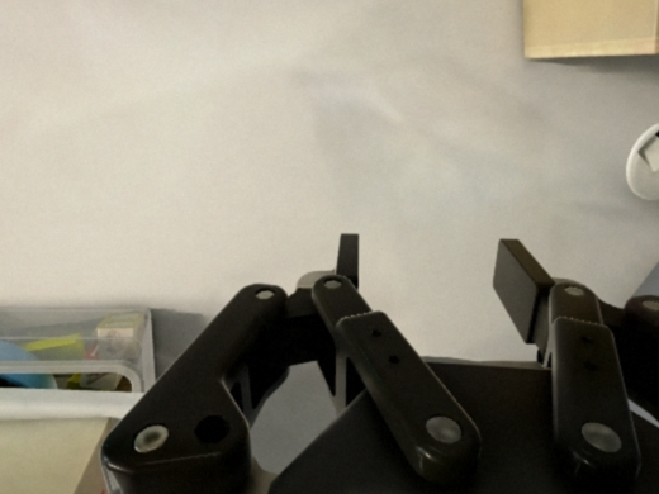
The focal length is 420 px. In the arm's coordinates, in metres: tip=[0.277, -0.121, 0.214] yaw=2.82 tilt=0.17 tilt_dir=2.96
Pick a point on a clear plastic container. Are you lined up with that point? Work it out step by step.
Clear plastic container: at (113, 347)
Spot straight below the gripper: (344, 150)
Offset right in the image ≈ -0.188 m
Offset up in the image ≈ -0.133 m
Image right, in the arm's axes = (cos(yaw), sin(yaw)) = (cos(2.82), sin(2.82)) = (-0.949, 0.316)
Image up, in the arm's axes = (-sin(yaw), cos(yaw)) = (-0.316, -0.949)
Move = offset right × image right + offset up × image up = -0.188 × (-0.949, 0.316) + (-0.133) × (-0.316, -0.949) = (0.220, 0.067) m
Goal = tip + move = (0.277, -0.121) + (0.220, 0.067) = (0.497, -0.054) m
Length of the move = √(0.220² + 0.067²) = 0.230 m
Lined up (within 0.02 m)? 0.230 ≥ 0.02, so no
